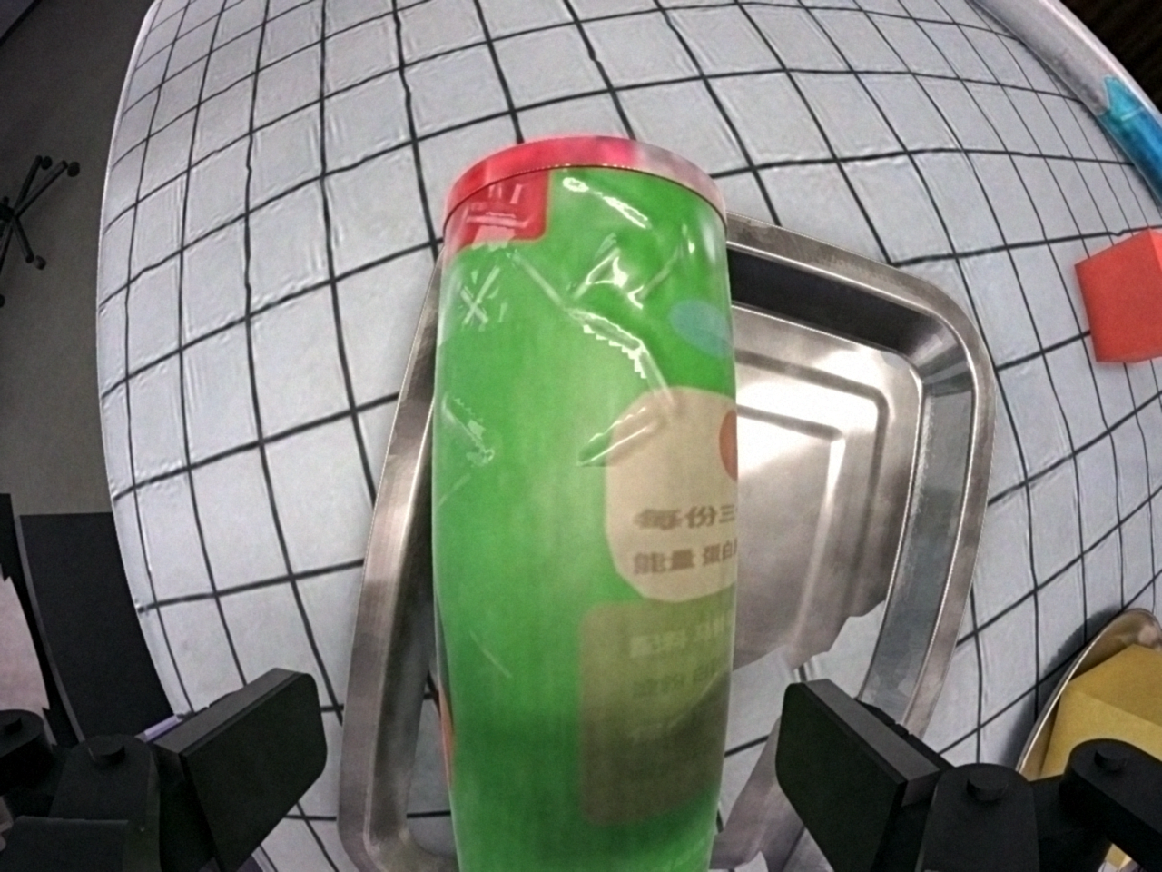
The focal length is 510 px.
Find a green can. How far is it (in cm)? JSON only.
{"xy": [562, 534], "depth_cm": 7.8}
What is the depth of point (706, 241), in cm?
9.2
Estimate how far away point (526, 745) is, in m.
0.076
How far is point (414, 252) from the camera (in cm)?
15.3
